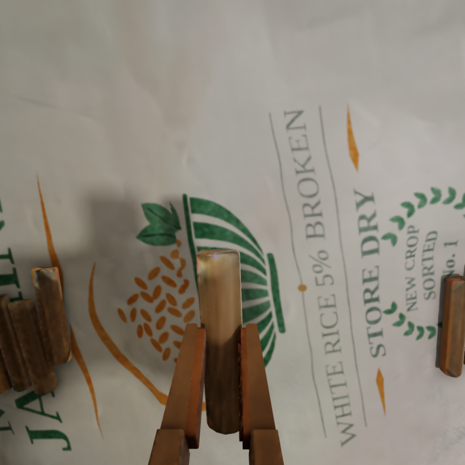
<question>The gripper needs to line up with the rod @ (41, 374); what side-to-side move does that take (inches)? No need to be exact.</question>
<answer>6 inches to the left.</answer>
